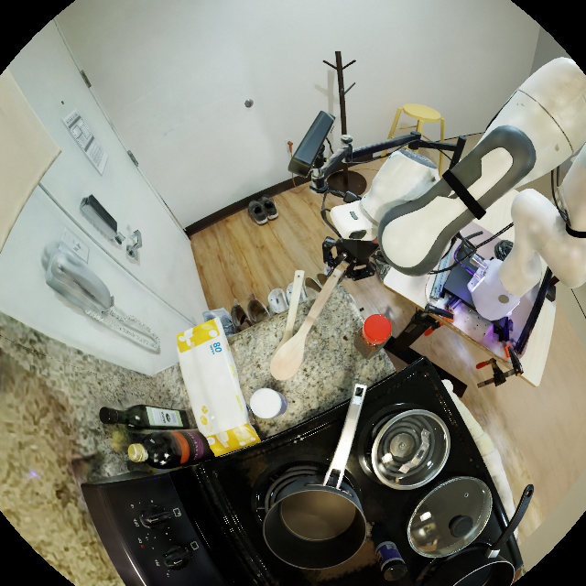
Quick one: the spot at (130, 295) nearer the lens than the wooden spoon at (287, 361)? no
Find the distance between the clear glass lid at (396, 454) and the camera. 39.3 cm
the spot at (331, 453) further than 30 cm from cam yes
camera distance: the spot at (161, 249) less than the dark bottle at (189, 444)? no
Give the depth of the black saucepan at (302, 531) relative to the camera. 35.2 cm
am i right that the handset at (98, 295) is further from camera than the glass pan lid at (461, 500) yes
